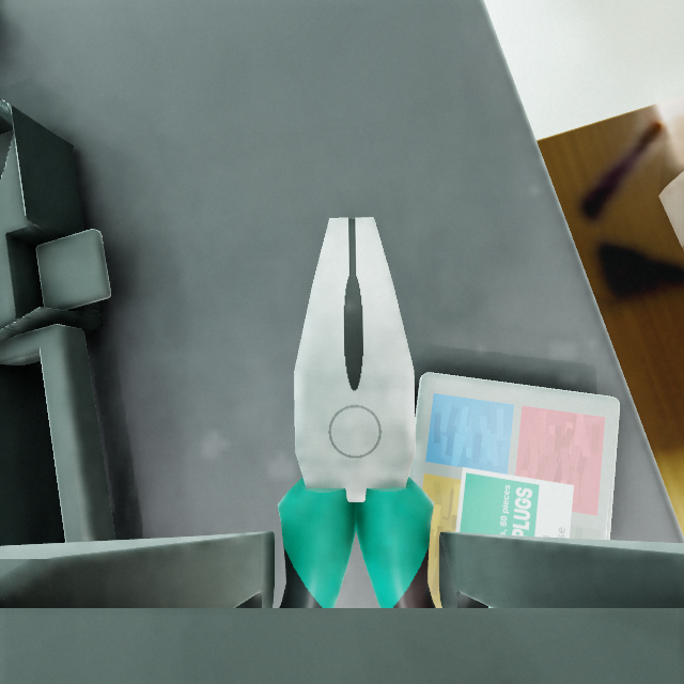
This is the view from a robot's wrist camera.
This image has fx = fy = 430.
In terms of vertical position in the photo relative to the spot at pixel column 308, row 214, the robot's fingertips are further down.
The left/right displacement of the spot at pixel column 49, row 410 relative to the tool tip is 12.2 cm to the left.
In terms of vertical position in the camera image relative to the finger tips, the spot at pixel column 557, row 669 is further down.
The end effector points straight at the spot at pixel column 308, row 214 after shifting 1.9 cm to the left and 11.1 cm up.
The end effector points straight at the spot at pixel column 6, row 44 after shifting 18.8 cm to the left and 21.6 cm up.
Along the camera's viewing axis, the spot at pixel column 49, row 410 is 17.4 cm out.
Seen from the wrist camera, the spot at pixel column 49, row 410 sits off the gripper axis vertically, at 2.3 cm up.
